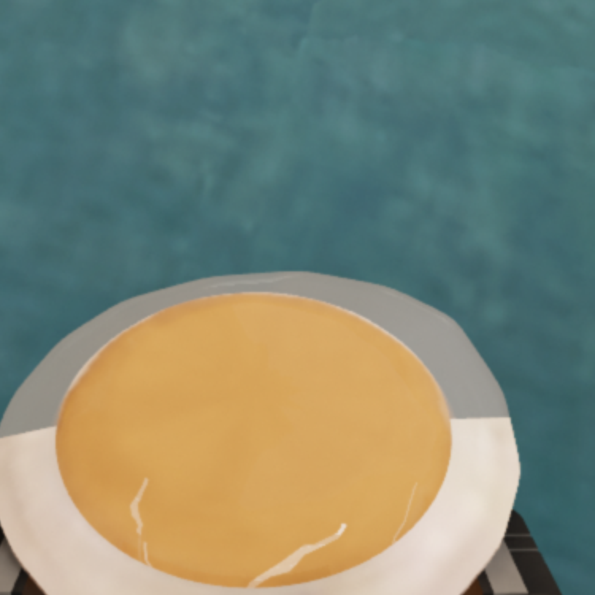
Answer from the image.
farther of the surface at <522, 162> and the surface at <127, 459>: The surface at <522, 162>.
the surface at <365, 430> range from camera: 14.4 centimeters.
range to the surface at <8, 289>: 25.4 centimeters.
camera depth of the surface at <164, 191>: 26.9 centimeters.
